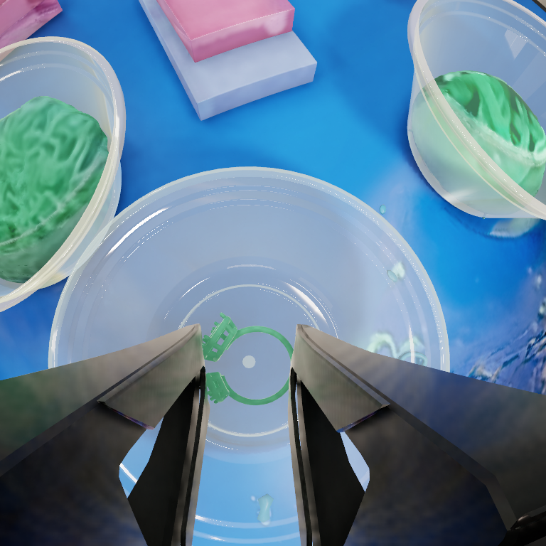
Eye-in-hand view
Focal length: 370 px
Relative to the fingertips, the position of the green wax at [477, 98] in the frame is higher.
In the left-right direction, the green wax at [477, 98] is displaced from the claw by 0.114 metres right.
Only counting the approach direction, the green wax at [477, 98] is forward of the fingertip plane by 0.085 metres.
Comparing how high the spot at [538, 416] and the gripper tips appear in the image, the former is lower.
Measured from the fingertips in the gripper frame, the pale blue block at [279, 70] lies 0.017 metres right, 0.090 metres up and 0.119 metres forward.
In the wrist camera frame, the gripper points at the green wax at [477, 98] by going up.
